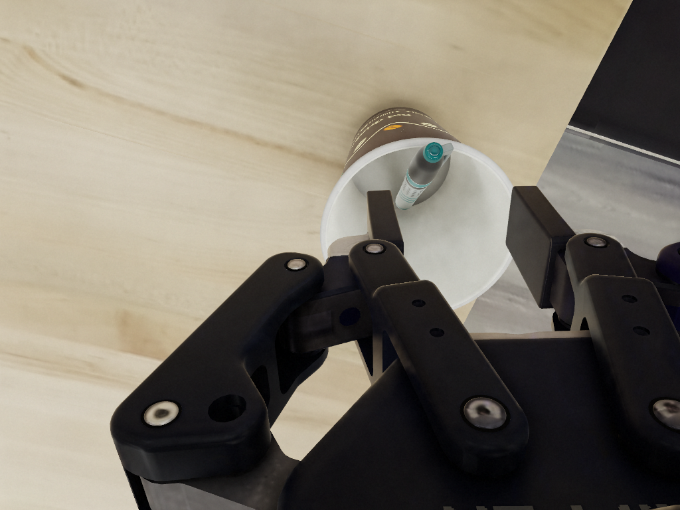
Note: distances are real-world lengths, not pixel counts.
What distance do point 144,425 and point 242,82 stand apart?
0.261m

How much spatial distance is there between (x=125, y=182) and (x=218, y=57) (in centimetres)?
10.3

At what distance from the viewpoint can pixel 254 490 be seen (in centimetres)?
7.8

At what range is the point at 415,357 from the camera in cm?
8.3

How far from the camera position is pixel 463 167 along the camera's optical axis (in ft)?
0.962

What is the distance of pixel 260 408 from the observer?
8.1cm

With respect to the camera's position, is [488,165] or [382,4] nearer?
[488,165]

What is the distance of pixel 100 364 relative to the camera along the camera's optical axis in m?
0.413

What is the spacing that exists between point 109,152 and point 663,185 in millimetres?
1326

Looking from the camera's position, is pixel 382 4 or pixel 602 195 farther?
pixel 602 195

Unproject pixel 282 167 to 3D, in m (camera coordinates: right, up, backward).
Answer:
(-0.036, 0.055, -0.331)

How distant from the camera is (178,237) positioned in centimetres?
35.6

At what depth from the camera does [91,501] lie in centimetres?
49.7

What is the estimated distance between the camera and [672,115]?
1.186m

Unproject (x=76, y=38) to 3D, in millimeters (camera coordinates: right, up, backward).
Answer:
(-148, 121, -294)

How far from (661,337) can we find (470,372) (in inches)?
1.29

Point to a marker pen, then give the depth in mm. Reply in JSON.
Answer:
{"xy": [405, 196], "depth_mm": 274}

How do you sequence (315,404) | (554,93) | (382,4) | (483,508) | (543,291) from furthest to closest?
(315,404), (554,93), (382,4), (543,291), (483,508)
